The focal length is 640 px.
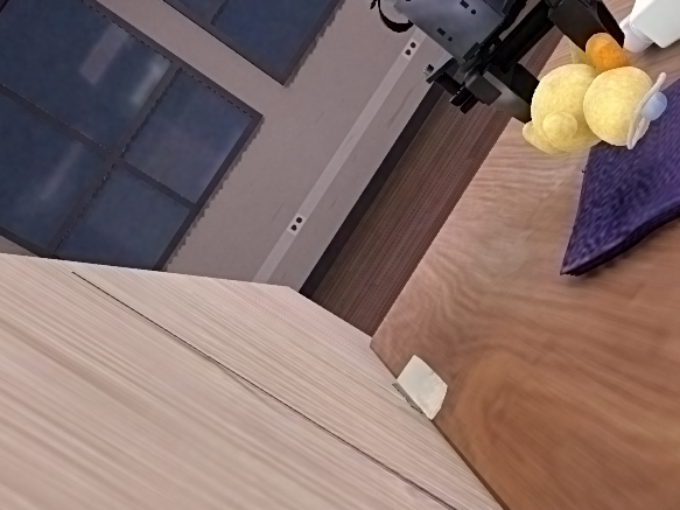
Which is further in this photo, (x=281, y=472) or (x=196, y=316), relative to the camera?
(x=196, y=316)

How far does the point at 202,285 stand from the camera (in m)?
0.34

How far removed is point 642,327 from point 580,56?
0.13 meters

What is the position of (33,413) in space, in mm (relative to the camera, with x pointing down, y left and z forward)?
(27, 52, 117)

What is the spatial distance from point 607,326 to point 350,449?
0.408ft

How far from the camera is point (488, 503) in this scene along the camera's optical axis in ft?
0.82

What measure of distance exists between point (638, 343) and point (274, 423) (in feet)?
0.47

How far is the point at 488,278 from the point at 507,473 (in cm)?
15.3

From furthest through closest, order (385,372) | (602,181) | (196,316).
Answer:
1. (385,372)
2. (602,181)
3. (196,316)

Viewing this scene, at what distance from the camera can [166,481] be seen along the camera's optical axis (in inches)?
4.73

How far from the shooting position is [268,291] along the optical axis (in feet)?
1.58

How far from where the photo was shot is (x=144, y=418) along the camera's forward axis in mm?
141

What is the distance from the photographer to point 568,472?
0.756 ft

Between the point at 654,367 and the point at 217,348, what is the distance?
0.16 meters

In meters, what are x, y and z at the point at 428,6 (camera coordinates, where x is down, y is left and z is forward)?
(-0.105, -0.038, 0.269)

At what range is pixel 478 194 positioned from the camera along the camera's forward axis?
0.50 metres

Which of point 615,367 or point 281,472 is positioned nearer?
point 281,472

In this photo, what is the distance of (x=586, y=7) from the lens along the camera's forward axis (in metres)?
0.27

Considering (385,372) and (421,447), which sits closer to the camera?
(421,447)

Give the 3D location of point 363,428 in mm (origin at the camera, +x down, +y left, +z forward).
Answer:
(67, -10, 246)

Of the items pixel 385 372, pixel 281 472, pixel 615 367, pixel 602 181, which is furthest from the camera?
pixel 385 372

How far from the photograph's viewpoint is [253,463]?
15.1 cm

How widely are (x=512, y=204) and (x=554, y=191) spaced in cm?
4.9
